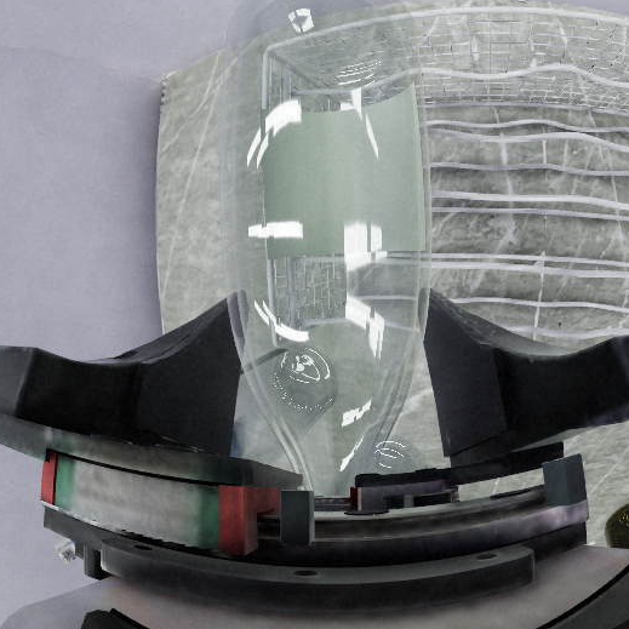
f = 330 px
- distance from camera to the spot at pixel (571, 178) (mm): 217
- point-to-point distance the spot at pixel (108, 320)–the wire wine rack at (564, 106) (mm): 633
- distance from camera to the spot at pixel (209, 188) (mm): 401
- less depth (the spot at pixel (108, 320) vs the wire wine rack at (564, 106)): wire wine rack at (564, 106)
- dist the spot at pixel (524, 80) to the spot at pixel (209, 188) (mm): 386
